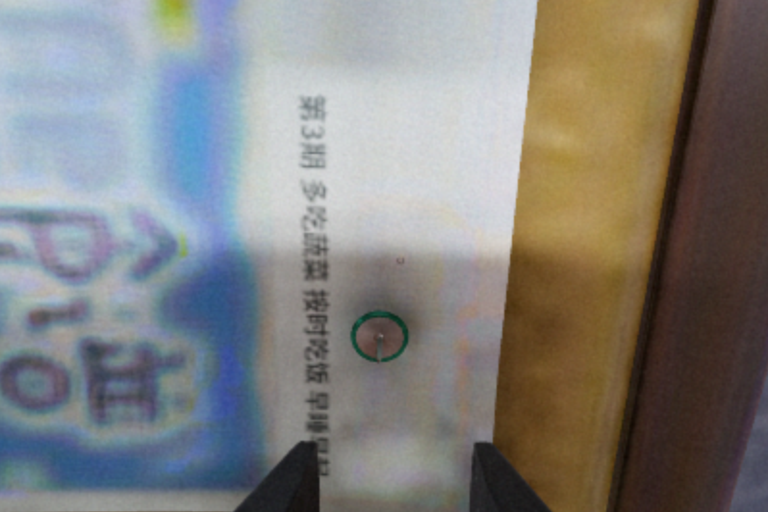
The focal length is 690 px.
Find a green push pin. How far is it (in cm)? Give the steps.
Location: (380, 328)
Opposite edges: (354, 323), (403, 348)
Apparent size = √((403 - 354)² + (348 - 323)²) = 55 px
Actual size ≈ 1.1 cm
Depth = focal length × actual size / apparent size = 690 × 1.1 / 55 = 13.8 cm
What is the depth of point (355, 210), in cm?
12.3
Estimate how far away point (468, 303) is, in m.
0.130
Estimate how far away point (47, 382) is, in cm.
13.5
